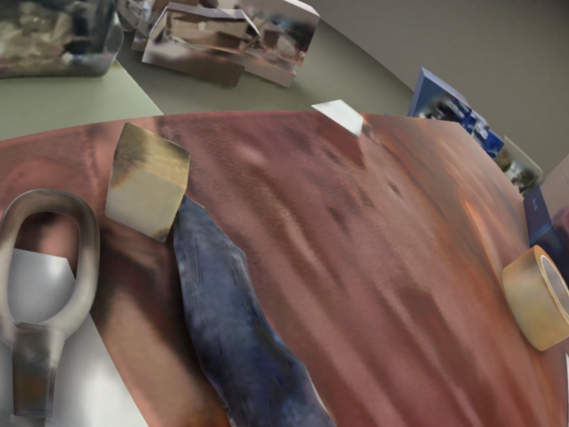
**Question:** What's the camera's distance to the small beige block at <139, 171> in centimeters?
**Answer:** 12

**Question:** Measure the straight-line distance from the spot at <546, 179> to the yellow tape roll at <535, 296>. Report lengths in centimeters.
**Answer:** 47

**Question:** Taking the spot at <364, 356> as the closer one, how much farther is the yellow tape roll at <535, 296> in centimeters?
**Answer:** 11

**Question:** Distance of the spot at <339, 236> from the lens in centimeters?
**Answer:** 22

